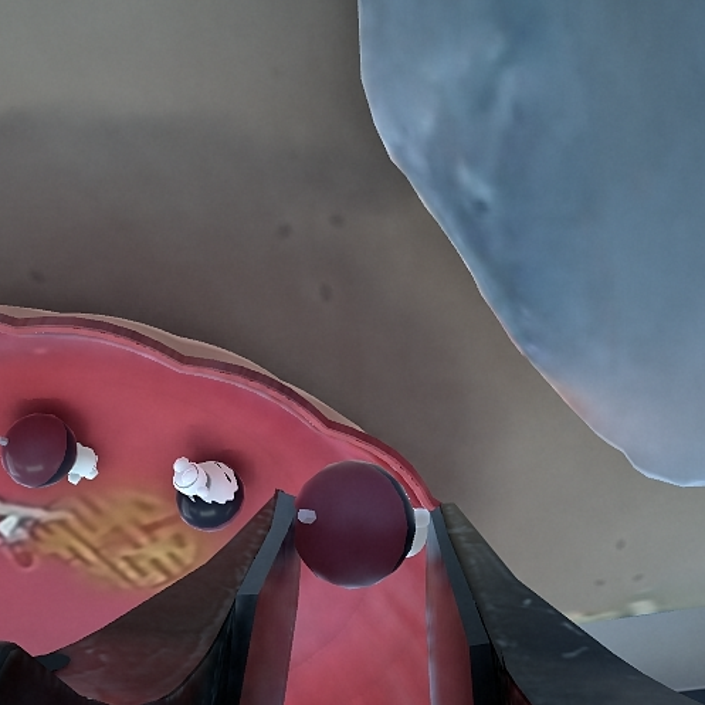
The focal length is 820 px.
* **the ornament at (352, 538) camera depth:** 127 mm
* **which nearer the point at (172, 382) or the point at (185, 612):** the point at (185, 612)
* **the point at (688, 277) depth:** 139 mm
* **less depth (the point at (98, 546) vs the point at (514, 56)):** the point at (514, 56)
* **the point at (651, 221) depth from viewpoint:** 131 mm
